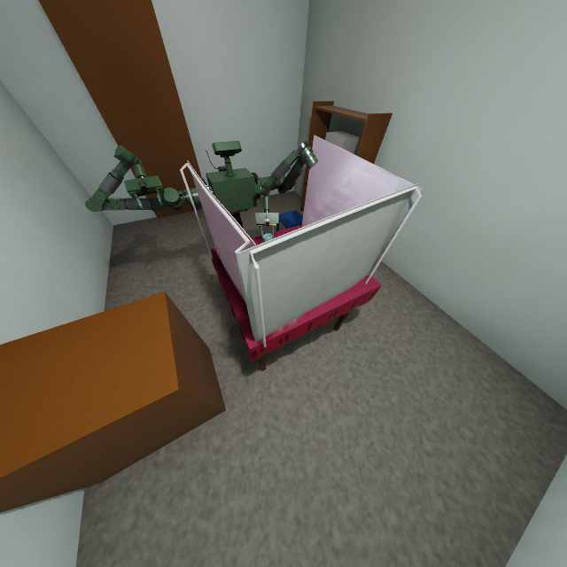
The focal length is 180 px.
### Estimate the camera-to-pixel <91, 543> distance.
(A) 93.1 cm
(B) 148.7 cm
(A) 93.1 cm

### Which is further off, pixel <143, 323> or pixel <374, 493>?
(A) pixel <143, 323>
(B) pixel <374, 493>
(B) pixel <374, 493>

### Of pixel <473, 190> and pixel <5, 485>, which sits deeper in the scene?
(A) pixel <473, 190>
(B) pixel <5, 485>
(A) pixel <473, 190>

